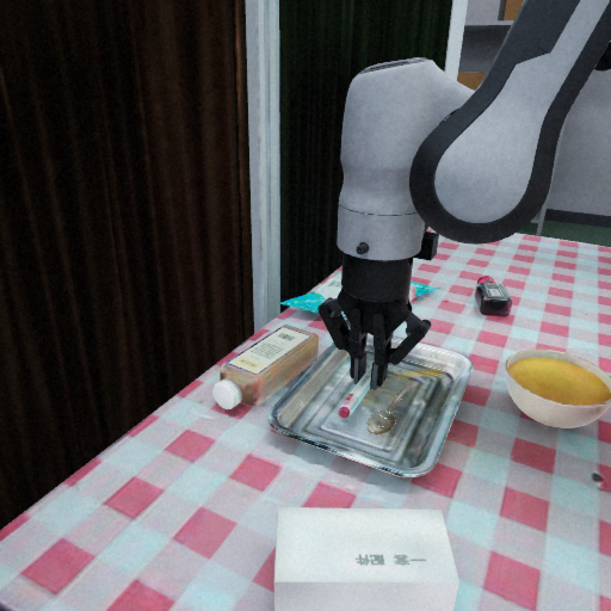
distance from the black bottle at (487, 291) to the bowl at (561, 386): 280 millimetres
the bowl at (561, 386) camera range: 578 millimetres
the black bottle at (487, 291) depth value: 834 millimetres
